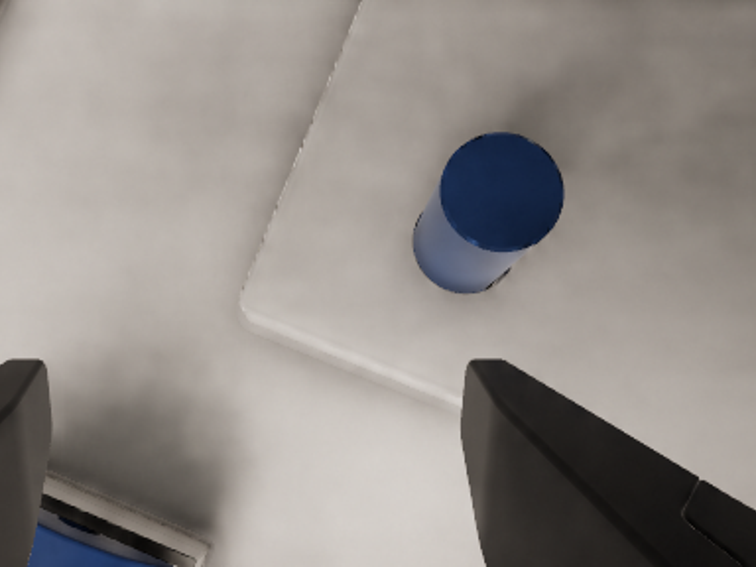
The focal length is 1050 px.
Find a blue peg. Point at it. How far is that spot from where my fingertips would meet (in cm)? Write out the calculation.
Where the fingertips would meet: at (256, 401), depth ≈ 12.2 cm
Blue peg: at (504, 188), depth ≈ 13.6 cm
Ahead = object depth − fingertip depth = 13.6 − 12.2 = 1.4 cm
Right of the fingertips ≈ 3.2 cm
Down from the fingertips ≈ -2.6 cm
Total distance = √(ahead² + right² + down²) = √(1.4² + 3.2² + (-2.6)²) = 4.4 cm
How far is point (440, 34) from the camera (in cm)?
17.6
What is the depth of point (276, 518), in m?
0.180
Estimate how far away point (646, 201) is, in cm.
17.0
